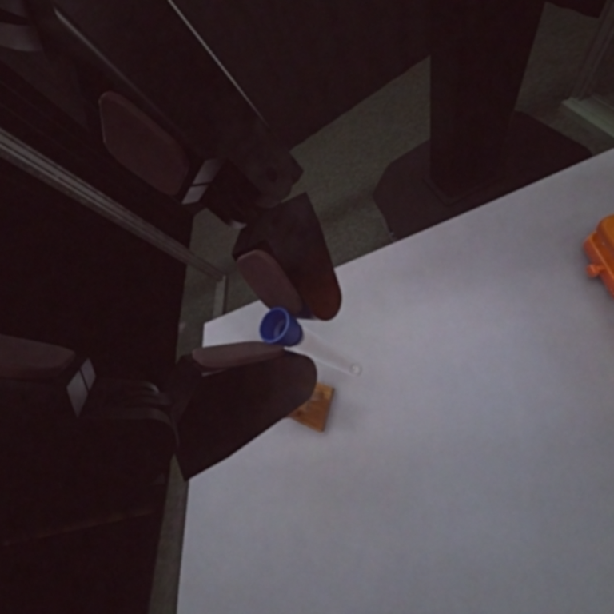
[request] What distance is the blue capped test tube at x=312, y=346 from the camera at? No need to be exact. Use a full sentence.
[reply] The range from the camera to the blue capped test tube at x=312, y=346 is 11 cm.
[request] Is distance camera to pixel x=225, y=149 smaller than 2.7 cm? True or false?
[reply] False
[request] Pixel x=308, y=389 — depth? No need to be exact. Use a full sentence.
[reply] From where the picture was taken, pixel x=308, y=389 is about 9 cm away.
[request] Quick one: depth of pixel x=394, y=557? No need to be exact. Use a full sentence.
[reply] Pixel x=394, y=557 appears at a camera distance of 25 cm.
[request] Depth to pixel x=204, y=66, please. No need to be exact. Use a full sentence.
[reply] The camera is separated from pixel x=204, y=66 by 6 cm.
